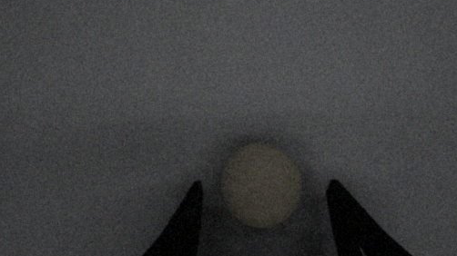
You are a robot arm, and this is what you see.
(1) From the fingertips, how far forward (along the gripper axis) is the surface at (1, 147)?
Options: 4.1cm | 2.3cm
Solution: 2.3cm
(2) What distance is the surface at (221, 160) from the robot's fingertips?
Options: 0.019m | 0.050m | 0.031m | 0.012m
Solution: 0.031m
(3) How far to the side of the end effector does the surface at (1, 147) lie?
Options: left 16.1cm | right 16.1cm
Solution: left 16.1cm
